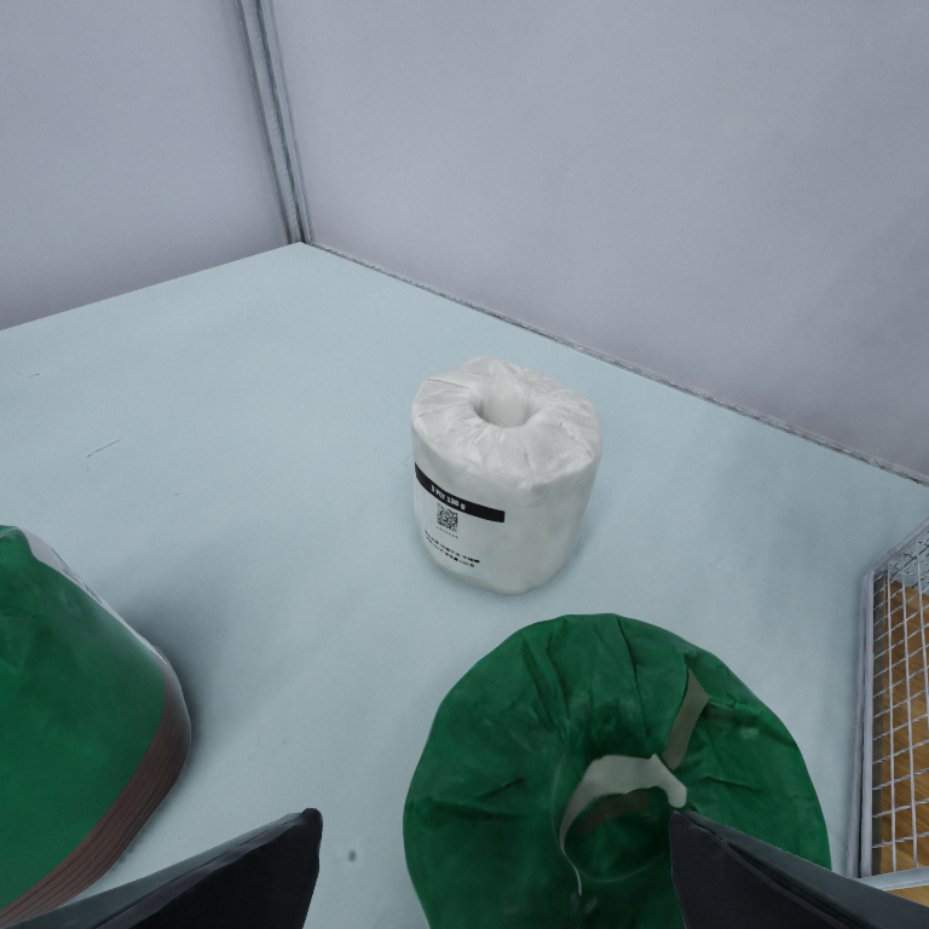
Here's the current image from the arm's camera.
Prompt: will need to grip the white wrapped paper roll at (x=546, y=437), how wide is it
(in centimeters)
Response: About 10.3 centimeters

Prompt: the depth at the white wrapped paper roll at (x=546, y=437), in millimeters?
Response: About 240 millimeters

